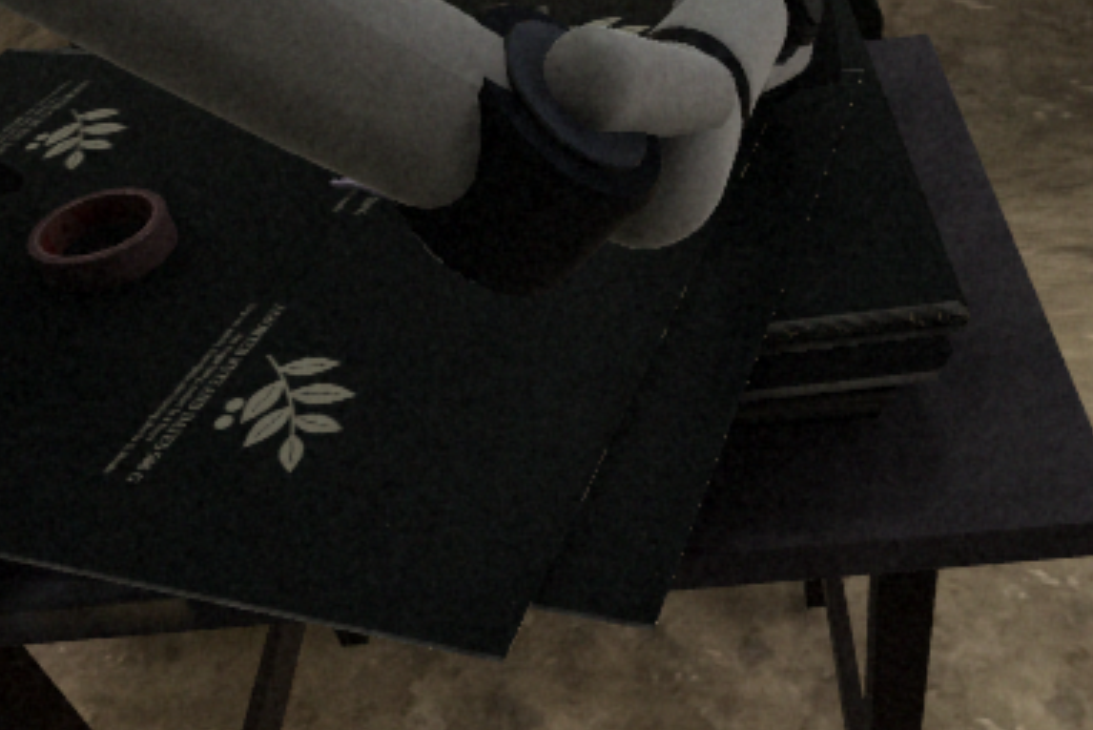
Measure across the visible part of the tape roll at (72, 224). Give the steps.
Actual size ≈ 9.3 cm
Edge pixels: (40, 271), (165, 208)
Size in pixels = √((165 − 40)² + (271 − 208)²) = 140 px
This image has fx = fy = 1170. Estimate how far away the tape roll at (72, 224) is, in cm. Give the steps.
Distance = focal length × actual size ÷ size in pixels = 1170 × 9.3 ÷ 140 = 77.7 cm
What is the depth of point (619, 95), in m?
0.40
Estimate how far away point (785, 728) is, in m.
1.53
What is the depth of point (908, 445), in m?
0.76
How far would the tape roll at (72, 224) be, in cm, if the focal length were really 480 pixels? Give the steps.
Distance = focal length × actual size ÷ size in pixels = 480 × 9.3 ÷ 140 = 31.9 cm
